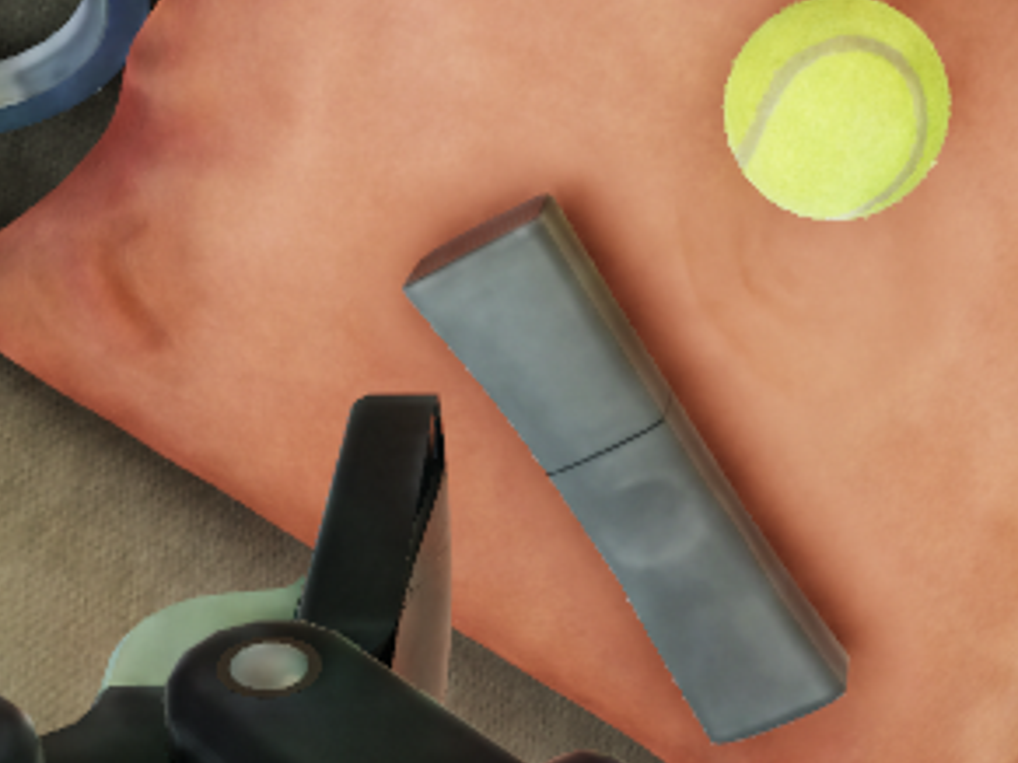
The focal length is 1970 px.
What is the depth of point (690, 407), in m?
0.626
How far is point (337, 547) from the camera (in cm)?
13.0
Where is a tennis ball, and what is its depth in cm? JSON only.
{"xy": [858, 134], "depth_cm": 53.8}
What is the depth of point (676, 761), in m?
0.693
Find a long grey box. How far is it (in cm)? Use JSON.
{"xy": [743, 663], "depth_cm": 63.0}
